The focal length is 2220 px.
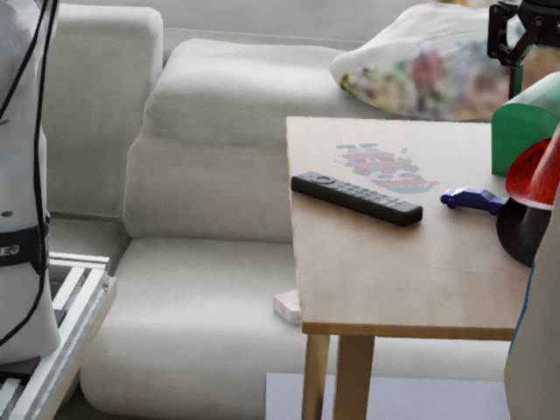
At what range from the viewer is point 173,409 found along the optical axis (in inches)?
129.46

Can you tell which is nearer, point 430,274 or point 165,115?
point 430,274

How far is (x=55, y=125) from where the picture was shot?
3.700 meters

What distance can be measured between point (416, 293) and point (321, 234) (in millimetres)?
167

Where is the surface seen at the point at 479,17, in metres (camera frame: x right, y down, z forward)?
(0.321, -0.311, 3.580)

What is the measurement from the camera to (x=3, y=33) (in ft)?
6.831

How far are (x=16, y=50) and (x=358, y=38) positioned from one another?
6.823 ft

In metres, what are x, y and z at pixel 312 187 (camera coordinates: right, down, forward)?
(0.033, -0.023, 2.248)

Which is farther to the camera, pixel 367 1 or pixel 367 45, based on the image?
pixel 367 1

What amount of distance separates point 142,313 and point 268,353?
0.687 feet

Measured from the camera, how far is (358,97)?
11.743ft

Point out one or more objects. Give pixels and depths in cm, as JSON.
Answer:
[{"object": "small blue toy car", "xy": [462, 198], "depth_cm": 223.5}, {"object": "black remote", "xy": [362, 204], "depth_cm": 220.8}]

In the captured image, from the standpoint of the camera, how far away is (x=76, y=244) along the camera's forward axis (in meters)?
3.600

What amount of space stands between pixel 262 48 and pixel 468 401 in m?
0.992

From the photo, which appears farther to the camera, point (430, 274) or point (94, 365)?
point (94, 365)

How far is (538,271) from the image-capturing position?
65.65 inches

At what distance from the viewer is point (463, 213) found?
2231mm

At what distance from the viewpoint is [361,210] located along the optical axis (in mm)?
2211
